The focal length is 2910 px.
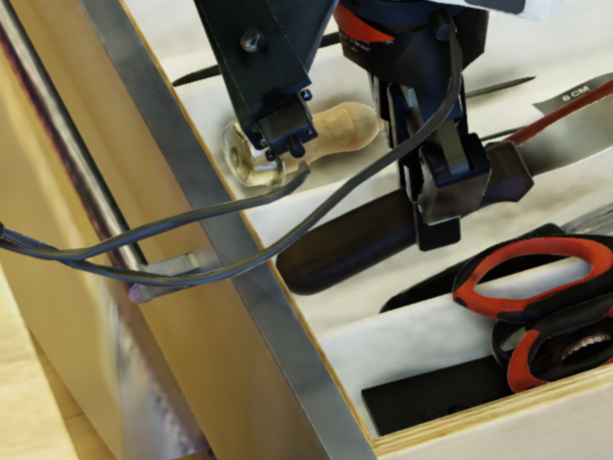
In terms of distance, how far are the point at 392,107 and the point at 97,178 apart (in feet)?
0.51

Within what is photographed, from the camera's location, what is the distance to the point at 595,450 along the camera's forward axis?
1337mm

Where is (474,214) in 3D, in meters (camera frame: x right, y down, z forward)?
(0.087, -0.008, 1.500)

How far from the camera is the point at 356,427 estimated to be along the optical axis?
1255 millimetres

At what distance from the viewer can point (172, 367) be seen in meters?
1.49

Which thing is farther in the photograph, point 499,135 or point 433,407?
point 499,135

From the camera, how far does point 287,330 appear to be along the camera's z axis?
1.30m

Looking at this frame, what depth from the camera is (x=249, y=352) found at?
1324 mm

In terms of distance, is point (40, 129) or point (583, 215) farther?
point (40, 129)

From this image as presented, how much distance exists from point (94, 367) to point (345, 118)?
78.4 cm

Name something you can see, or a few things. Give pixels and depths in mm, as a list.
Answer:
- straight spatula (543,154): 1425 mm

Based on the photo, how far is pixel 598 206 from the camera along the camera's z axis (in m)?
1.51

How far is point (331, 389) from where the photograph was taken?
4.168 ft

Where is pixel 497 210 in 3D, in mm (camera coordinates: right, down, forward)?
(99, -10, 1504)

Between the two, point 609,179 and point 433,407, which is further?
point 609,179

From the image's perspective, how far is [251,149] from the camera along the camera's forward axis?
1495 mm

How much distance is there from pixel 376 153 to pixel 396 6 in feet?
0.85

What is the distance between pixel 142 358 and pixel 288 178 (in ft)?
2.31
